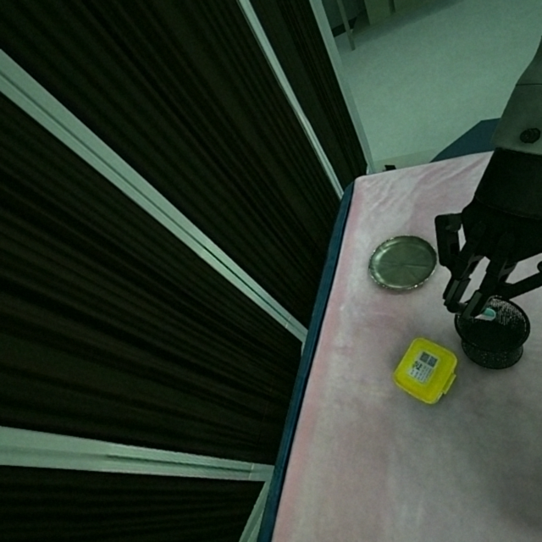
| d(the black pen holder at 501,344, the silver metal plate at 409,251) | 24.8 cm |
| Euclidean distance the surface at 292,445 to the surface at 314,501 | 9.2 cm |
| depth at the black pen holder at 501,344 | 49.3 cm |
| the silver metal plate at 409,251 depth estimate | 66.5 cm |
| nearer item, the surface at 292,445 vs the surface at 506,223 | the surface at 506,223 |
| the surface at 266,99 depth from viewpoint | 79.4 cm |
